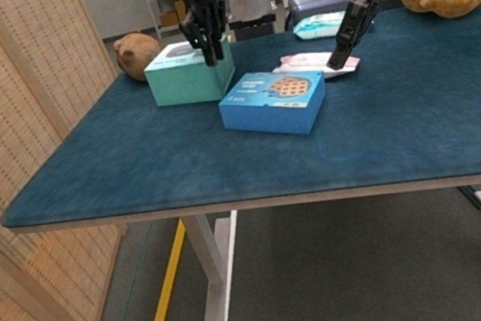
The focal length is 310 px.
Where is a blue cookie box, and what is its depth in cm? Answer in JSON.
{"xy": [264, 109], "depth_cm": 52.7}
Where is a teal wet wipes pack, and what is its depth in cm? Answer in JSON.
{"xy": [306, 32], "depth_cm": 85.6}
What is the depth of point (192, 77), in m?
0.679
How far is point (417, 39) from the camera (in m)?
0.719
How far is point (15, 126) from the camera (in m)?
0.947
